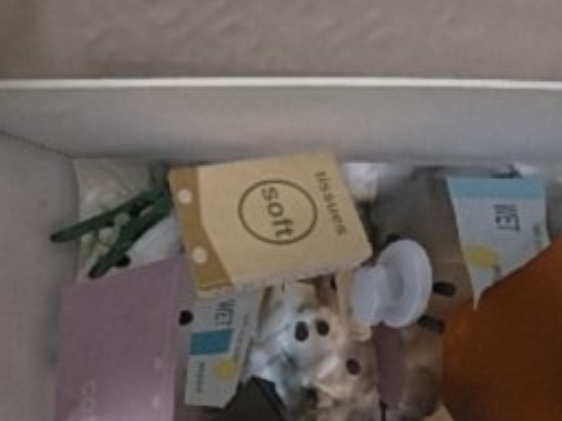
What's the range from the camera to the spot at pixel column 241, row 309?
Roughly 167 millimeters from the viewpoint.

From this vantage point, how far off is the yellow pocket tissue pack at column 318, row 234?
It's about 150 millimeters away.

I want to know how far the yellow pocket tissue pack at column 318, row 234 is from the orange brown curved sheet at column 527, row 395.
The distance is about 109 millimeters.

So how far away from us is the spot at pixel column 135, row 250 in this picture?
Somewhere near 189 millimeters.

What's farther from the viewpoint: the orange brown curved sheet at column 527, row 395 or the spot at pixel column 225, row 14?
The spot at pixel column 225, row 14 is further.

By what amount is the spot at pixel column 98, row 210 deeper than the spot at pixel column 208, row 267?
The gap is 53 millimeters.

